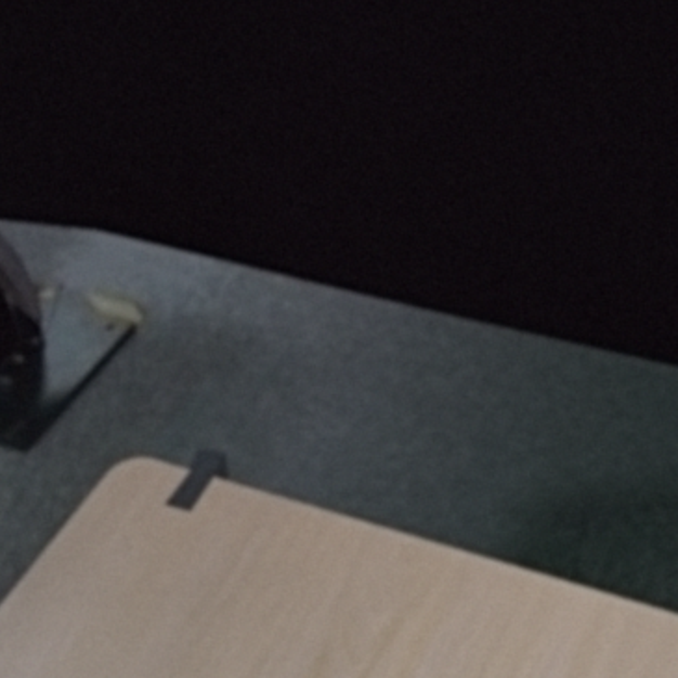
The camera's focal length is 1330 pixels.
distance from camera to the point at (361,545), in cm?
94 centimetres
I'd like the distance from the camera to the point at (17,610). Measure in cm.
92 centimetres
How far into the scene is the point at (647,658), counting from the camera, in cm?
86 centimetres
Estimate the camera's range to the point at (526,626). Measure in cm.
88 centimetres
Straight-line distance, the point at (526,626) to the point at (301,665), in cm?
15 centimetres
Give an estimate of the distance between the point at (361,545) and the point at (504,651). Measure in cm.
13 centimetres
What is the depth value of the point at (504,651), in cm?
87 centimetres
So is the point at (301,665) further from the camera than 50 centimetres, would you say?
yep
